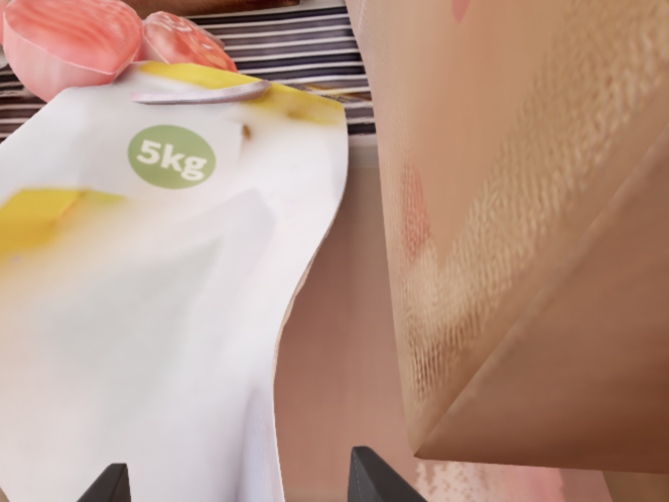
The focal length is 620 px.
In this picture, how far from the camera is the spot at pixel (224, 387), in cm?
21.5cm.

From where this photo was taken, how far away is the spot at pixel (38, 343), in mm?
280mm.

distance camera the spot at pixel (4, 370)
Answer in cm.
27.3cm.

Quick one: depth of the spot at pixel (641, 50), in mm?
80mm.

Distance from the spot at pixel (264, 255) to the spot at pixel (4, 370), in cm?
13.4cm.

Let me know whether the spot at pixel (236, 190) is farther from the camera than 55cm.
No.

